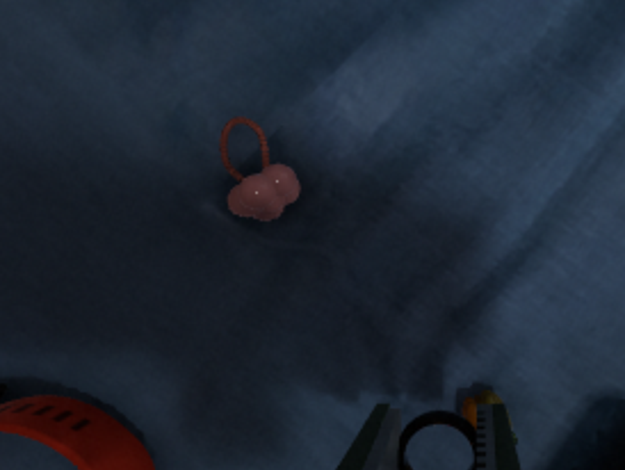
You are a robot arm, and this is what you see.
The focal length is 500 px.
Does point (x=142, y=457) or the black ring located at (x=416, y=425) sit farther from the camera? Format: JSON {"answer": "point (x=142, y=457)"}
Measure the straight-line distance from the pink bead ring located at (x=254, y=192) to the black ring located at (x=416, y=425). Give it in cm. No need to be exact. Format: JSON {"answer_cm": 8}
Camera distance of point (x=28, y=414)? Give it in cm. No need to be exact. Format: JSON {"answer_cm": 19}
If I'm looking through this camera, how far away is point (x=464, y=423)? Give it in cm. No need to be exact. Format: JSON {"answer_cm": 12}
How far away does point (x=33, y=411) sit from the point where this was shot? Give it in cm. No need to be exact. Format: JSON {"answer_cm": 19}
